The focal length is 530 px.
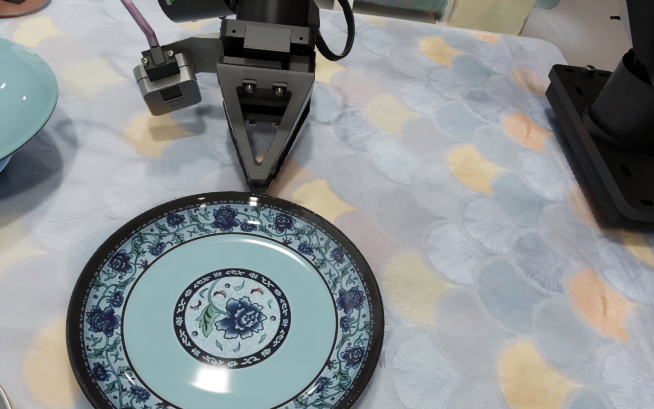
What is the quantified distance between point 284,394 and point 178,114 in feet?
0.865

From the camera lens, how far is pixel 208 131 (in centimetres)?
44.4

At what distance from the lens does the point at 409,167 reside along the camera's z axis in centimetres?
45.1

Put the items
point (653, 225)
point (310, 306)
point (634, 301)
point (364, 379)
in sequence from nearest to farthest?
point (364, 379) → point (310, 306) → point (634, 301) → point (653, 225)

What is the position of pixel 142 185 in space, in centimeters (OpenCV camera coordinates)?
(-13.5, -1.4, 39.1)

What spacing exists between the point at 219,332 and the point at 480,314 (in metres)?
0.171

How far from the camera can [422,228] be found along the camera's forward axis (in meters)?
0.404

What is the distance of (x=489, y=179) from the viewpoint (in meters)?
0.456

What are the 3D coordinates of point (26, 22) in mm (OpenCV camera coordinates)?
(-291, -176, 514)

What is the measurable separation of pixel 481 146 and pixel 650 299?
0.602 feet

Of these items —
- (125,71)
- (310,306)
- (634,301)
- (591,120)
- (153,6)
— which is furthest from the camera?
(153,6)

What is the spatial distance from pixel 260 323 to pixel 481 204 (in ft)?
0.695

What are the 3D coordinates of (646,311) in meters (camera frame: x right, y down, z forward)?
(0.229, 0.077, 0.381)

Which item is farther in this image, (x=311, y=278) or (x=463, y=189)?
(x=463, y=189)

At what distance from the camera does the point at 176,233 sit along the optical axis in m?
0.353

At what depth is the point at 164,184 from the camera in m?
0.395

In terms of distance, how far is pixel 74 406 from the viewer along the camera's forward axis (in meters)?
0.277

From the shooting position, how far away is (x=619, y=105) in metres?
0.424

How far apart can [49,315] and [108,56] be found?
0.279m

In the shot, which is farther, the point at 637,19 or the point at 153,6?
the point at 153,6

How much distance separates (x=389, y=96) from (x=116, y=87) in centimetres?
25.2

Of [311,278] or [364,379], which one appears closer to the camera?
[364,379]

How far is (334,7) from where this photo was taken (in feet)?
2.145
